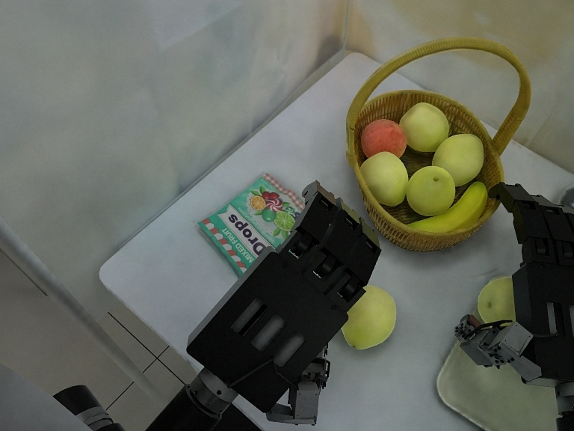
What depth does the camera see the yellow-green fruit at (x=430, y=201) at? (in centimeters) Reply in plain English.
Measured from the camera, the yellow-green fruit at (x=430, y=201) is 80.0 cm away.
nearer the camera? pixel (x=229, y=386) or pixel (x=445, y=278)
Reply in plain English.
Between pixel (x=229, y=386) and pixel (x=445, y=278), the lens is nearest to pixel (x=229, y=386).
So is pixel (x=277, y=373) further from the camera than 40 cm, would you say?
yes
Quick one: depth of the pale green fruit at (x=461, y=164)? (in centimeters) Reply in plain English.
The z-distance from the camera to the pale green fruit at (x=461, y=164) is 82.6 cm.
